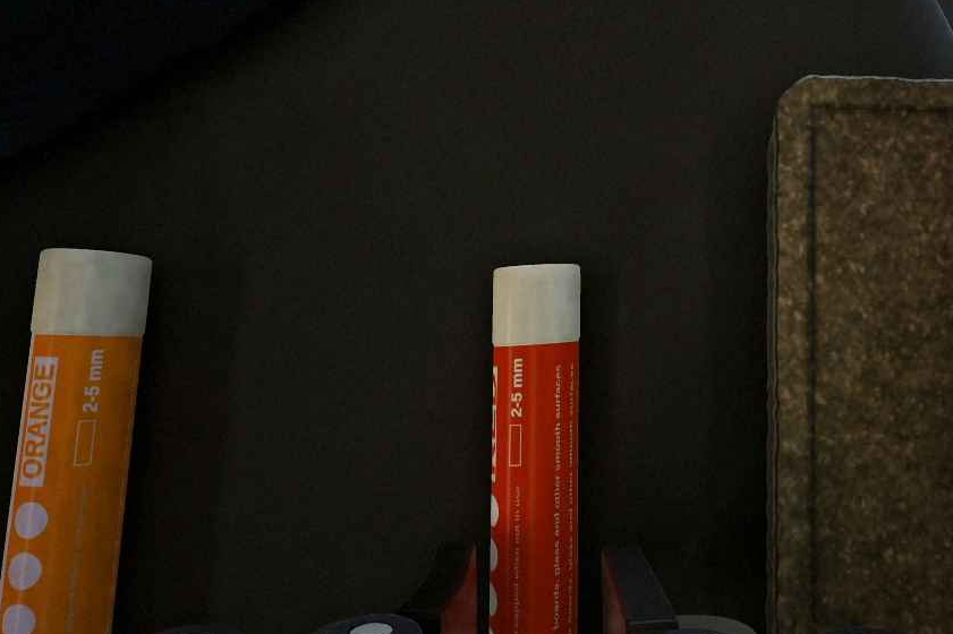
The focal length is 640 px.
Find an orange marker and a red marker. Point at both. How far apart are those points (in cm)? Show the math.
Orange marker: pixel (71, 512), depth ≈ 11.6 cm
Red marker: pixel (547, 531), depth ≈ 12.6 cm
Offset in the image plane ≈ 8.7 cm
Depth offset = 12.6 - 11.6 = 1.0 cm
Total distance = √(offset in the image plane² + depth offset²) = √(8.7² + 1.0²) = 8.8 cm
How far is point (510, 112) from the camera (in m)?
0.147
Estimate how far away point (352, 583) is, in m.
0.135
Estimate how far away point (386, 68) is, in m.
0.148
